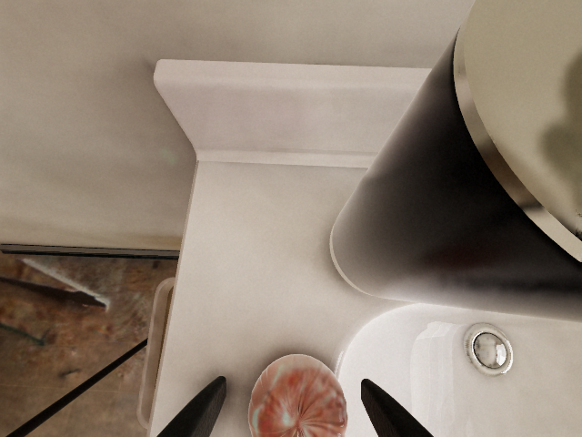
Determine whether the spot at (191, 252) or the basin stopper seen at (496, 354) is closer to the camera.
The spot at (191, 252)
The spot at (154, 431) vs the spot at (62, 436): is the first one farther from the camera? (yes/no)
No
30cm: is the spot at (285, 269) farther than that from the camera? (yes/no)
No
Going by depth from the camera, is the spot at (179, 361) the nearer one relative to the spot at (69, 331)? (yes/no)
Yes
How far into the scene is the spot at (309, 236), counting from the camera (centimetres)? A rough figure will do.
16cm
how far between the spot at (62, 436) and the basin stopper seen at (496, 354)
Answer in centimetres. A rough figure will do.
137cm
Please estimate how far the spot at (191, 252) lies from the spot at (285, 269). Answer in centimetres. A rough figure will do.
6cm
